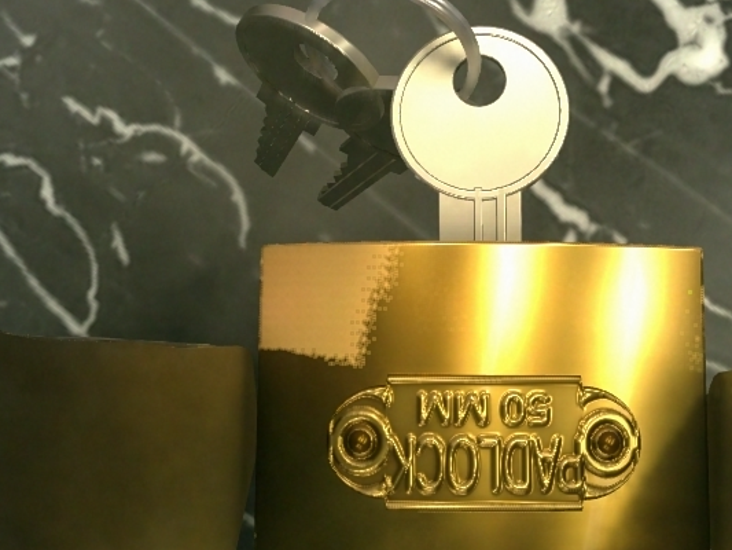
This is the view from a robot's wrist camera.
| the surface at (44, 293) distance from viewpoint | 18 centimeters |
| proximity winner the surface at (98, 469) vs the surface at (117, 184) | the surface at (98, 469) |
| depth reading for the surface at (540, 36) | 19 centimeters |
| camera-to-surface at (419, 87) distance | 12 centimeters |
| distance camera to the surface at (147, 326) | 18 centimeters |
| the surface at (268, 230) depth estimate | 19 centimeters |
